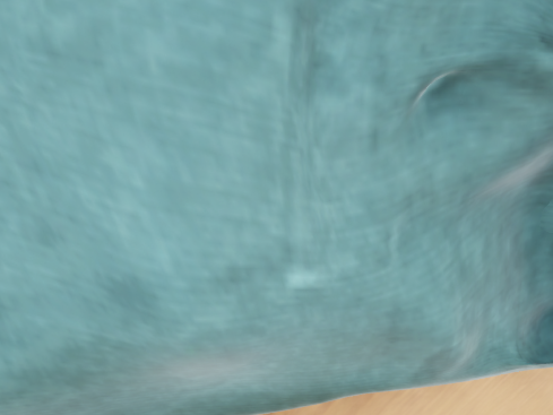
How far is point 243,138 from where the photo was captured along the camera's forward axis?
0.423ft

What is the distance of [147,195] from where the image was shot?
0.132 metres

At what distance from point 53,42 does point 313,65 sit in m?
0.034

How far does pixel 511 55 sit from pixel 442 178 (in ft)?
0.072

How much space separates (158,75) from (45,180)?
0.075 feet

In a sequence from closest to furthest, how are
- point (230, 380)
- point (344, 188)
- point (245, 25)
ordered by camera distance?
1. point (245, 25)
2. point (344, 188)
3. point (230, 380)

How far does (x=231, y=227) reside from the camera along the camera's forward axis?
0.137 m

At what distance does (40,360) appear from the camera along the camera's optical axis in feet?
0.477

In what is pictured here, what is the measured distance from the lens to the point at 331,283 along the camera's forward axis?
14.9 centimetres

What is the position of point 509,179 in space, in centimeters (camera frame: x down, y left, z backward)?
(-0.5, -3.7, -15.6)

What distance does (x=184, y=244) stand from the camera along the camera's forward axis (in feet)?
0.446

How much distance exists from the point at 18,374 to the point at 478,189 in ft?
0.252

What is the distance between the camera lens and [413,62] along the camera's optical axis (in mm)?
132

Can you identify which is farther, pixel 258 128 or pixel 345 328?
pixel 345 328

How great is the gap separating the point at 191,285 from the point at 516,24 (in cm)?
5.7

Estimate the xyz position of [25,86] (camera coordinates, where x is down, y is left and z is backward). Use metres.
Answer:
(-0.016, 0.032, -0.123)

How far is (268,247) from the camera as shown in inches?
5.55

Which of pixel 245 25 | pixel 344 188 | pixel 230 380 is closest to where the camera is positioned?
pixel 245 25

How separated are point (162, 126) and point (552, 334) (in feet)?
0.351

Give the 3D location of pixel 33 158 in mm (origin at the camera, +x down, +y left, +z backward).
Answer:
(-7, 33, -129)

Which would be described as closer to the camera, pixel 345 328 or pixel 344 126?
pixel 344 126

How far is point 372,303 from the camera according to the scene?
0.155 metres

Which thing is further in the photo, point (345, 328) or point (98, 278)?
point (345, 328)
